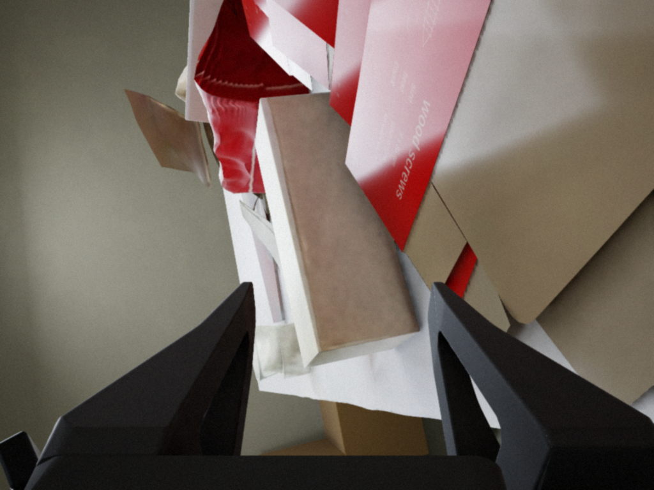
How far in front of the tool tip does the spot at pixel 345,350 sit along the gripper's pointing direction, ignoring sideways offset? (in inches) 7.0 inches
Estimate the left/right move needed to align the gripper with the spot at pixel 345,350. (in inches) 0.4 inches right
For the spot at pixel 539,5, what's the left/right correction for the gripper? (in inches) 3.0 inches right
To grab the spot at pixel 459,97, do I steer left or right? Right
Does the TCP fall short of the spot at pixel 459,97 after 3 inches along its heading? (yes/no) Yes
how far do the fingers have to go forward to get to the spot at pixel 539,5
(in inches) 3.8 inches
